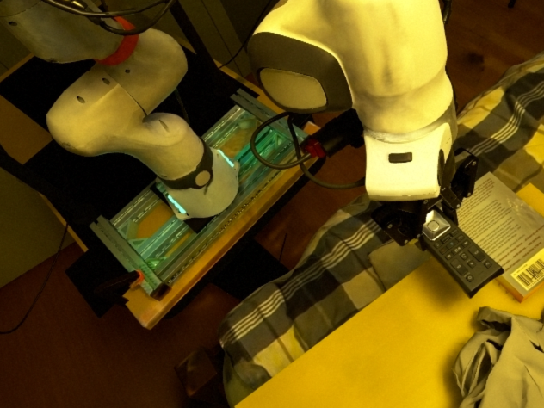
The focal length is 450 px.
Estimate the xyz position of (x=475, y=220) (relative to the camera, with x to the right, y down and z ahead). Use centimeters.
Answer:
(29.7, 2.4, 62.4)

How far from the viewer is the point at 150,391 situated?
1868 mm

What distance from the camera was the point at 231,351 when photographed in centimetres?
112.1

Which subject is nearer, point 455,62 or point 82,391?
point 82,391

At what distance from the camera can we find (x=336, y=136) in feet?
1.578

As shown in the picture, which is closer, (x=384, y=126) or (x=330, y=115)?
(x=384, y=126)

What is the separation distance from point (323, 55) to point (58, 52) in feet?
1.535

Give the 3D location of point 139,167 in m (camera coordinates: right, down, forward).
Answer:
(-0.339, -0.097, 1.250)

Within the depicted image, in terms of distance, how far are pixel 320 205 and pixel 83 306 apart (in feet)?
3.829

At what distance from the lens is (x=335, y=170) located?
2.083 metres

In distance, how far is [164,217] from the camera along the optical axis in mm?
1141

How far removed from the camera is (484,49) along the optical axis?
7.017ft

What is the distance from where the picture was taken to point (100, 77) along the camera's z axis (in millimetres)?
749

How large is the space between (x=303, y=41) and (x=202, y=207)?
692 mm

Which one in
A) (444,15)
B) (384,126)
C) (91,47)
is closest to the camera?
(384,126)

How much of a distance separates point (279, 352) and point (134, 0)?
1685 mm

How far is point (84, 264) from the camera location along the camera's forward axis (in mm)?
1148
